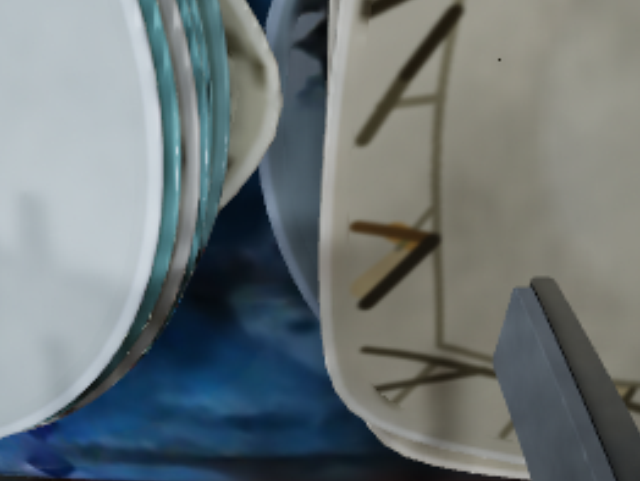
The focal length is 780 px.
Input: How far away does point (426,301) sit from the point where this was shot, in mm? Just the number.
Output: 208
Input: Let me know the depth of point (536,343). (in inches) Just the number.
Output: 4.5
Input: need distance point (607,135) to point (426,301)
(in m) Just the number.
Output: 0.065
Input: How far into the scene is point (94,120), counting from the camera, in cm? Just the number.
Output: 14.1
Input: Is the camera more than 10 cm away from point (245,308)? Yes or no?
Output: yes
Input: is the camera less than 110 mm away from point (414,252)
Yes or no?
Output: no
